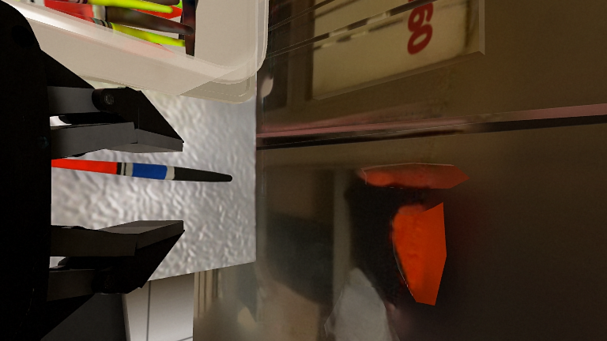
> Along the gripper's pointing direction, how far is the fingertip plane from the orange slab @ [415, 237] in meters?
It's 0.206 metres.
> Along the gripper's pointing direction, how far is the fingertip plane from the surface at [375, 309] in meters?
It's 0.240 metres.
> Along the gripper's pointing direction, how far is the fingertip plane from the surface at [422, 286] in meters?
It's 0.184 metres.
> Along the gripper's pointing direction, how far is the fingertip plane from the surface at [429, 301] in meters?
It's 0.173 metres.
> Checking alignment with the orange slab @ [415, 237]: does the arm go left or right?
Right.
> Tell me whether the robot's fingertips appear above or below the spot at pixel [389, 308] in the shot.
In the shot, the robot's fingertips are above the spot at pixel [389, 308].
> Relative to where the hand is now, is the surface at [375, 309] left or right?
Right!
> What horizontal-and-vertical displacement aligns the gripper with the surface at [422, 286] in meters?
Jog 0.188 metres to the right and 0.113 metres down.
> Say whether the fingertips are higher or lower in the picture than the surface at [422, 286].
The fingertips are higher in the picture.
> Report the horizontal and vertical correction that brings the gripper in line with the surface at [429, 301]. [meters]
That's 0.192 metres to the right and 0.124 metres down.
